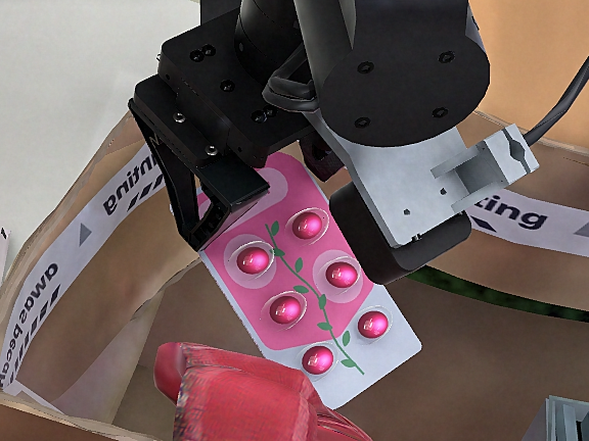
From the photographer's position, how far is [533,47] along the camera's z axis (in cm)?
77.7

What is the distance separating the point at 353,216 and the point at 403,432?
0.486 metres

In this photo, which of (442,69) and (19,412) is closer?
(442,69)

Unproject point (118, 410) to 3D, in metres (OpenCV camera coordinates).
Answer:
(-0.123, 0.133, 1.034)

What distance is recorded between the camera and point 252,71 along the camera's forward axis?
583 millimetres

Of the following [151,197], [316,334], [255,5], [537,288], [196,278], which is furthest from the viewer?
[196,278]

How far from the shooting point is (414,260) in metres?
0.566

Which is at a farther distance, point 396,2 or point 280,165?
point 280,165

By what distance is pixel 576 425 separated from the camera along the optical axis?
82.3cm

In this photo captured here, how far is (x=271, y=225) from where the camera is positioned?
68.2 cm

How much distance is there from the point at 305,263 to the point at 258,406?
127 mm

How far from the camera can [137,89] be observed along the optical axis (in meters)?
0.597

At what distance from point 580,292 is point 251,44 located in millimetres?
317

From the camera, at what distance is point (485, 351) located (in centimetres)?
91.1

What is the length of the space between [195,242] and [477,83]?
20.4 centimetres

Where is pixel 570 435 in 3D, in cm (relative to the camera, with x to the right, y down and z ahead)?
(15.1, 11.8, 81.8)

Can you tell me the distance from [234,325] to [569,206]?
28.4 centimetres

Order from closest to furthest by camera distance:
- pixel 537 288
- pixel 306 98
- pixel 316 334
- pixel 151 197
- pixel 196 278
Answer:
pixel 306 98 < pixel 316 334 < pixel 151 197 < pixel 537 288 < pixel 196 278

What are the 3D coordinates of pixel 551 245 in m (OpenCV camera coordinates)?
(0.137, 0.013, 0.794)

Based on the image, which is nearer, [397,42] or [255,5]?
[397,42]

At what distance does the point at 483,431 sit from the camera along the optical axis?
3.265 feet

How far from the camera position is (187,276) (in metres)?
0.948

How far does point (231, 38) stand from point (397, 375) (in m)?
0.419
